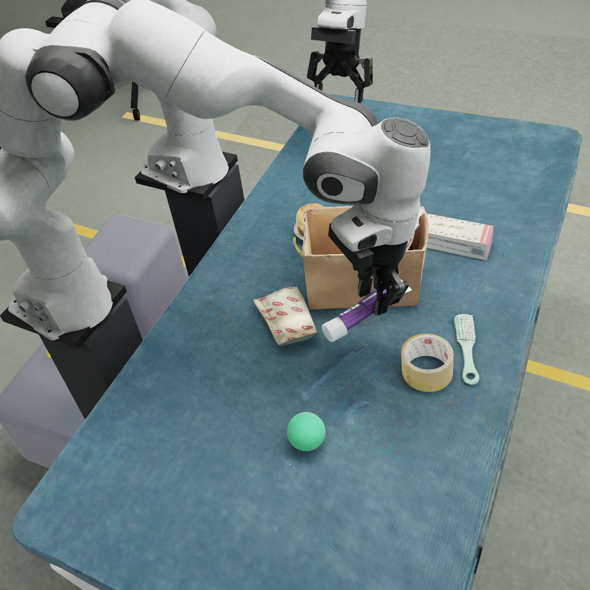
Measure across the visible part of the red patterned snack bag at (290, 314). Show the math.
True span ≈ 8.5 cm
Edge pixels: (267, 324), (307, 308)
Span in the image = √((307 − 267)² + (324 − 308)²) = 43 px
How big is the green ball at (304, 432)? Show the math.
True span ≈ 6.4 cm
Edge pixels: (289, 440), (323, 423)
Span in the image = √((323 − 289)² + (440 − 423)²) = 38 px
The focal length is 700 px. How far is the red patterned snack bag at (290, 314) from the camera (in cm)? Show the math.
Distance = focal length × true span ÷ span in the image = 700 × 8.5 ÷ 43 = 138.4 cm
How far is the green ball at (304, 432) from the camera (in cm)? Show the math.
Distance = focal length × true span ÷ span in the image = 700 × 6.4 ÷ 38 = 117.9 cm
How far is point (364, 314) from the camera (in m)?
1.198
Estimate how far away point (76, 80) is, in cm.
92.1
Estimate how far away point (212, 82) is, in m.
0.938
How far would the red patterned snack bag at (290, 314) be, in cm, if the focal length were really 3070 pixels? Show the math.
Distance = focal length × true span ÷ span in the image = 3070 × 8.5 ÷ 43 = 606.9 cm
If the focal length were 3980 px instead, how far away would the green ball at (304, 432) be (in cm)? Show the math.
Distance = focal length × true span ÷ span in the image = 3980 × 6.4 ÷ 38 = 670.3 cm
